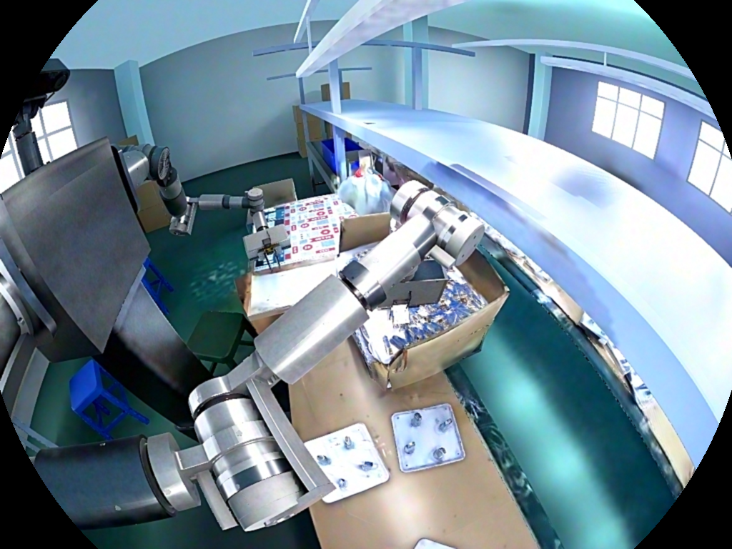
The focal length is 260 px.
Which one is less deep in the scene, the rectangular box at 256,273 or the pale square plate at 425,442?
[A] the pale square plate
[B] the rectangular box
A
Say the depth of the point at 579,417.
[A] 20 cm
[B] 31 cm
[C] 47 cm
C
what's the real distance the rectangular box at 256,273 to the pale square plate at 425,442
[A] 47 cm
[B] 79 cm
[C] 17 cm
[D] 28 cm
B
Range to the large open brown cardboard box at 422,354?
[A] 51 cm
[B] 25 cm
A
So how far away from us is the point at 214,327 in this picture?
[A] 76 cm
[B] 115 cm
B
